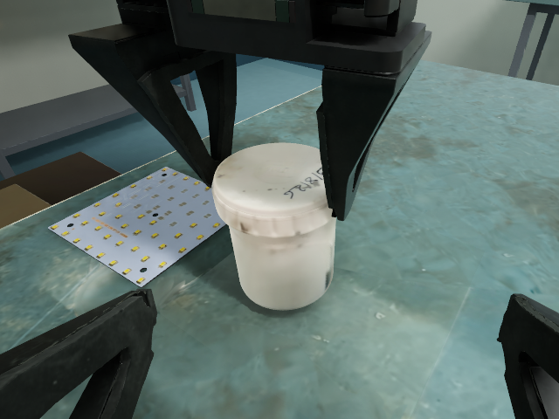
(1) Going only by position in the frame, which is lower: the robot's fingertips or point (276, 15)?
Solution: The robot's fingertips are lower in the frame.
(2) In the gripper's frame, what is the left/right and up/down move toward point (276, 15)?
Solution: Jog 1.4cm left and 6.6cm up.
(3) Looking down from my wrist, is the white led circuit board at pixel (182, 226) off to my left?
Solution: Yes
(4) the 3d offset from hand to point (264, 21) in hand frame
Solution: Go 1.7cm left, 6.5cm up and 4.1cm forward.
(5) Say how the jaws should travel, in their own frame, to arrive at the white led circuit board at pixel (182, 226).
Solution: Shift 10.7cm left, 7.0cm down and 14.7cm forward.
